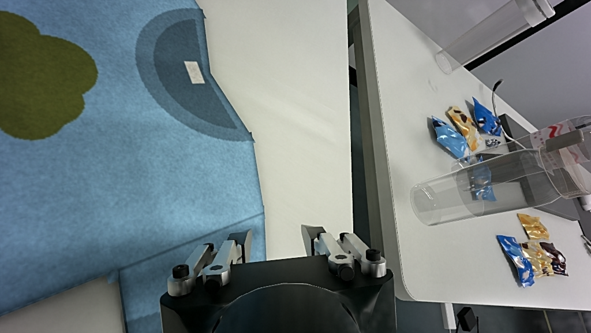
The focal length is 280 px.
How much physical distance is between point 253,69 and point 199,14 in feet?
0.249

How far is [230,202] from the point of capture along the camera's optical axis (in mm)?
237

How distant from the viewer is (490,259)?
46.4 cm

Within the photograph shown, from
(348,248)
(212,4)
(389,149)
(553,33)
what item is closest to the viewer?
(348,248)

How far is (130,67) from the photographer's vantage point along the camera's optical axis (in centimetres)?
22.9

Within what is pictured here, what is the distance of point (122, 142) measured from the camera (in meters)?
0.206

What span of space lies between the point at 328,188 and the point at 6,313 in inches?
10.19

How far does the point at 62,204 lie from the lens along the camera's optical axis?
0.573 feet

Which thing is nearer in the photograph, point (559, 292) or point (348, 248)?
point (348, 248)

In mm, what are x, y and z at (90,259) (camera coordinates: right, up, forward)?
(-128, -58, 173)

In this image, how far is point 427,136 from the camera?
490 mm

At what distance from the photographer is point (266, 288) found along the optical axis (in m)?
0.083

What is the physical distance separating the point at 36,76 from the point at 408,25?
656 millimetres

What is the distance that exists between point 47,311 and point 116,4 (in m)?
0.239

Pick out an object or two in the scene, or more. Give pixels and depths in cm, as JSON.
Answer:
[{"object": "blue snack packet", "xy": [460, 144], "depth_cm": 50.6}, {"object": "clear cylindrical container", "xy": [471, 43], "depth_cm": 57.8}, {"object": "clear bottle", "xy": [466, 193], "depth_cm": 32.7}]

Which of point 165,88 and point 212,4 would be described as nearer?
point 165,88

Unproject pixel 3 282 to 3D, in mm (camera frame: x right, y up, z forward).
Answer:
(-158, -63, 150)

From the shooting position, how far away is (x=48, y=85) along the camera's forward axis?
19.2 centimetres
